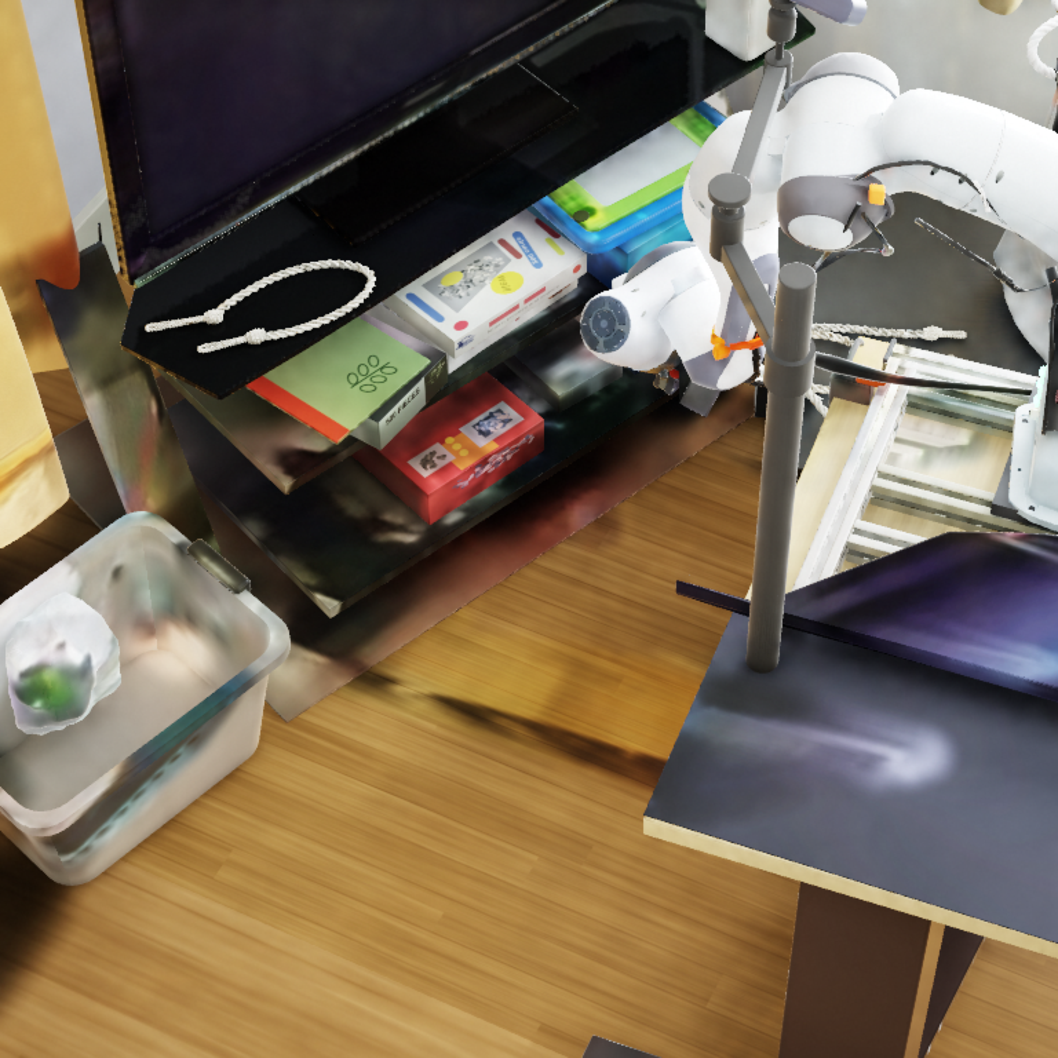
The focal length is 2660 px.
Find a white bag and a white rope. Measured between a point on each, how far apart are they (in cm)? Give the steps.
White bag: pixel (66, 653), depth ≈ 360.4 cm
White rope: pixel (933, 332), depth ≈ 359.8 cm
Difference across the image ≈ 125.1 cm
Depth difference = 360.4 - 359.8 = 0.6 cm
Distance = √(difference across the image² + depth difference²) = √(125.1² + 0.6²) = 125.1 cm
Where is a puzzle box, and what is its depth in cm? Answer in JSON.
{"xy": [387, 413], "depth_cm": 367.5}
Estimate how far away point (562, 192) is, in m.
3.846
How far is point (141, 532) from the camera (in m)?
3.716
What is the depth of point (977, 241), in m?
3.733
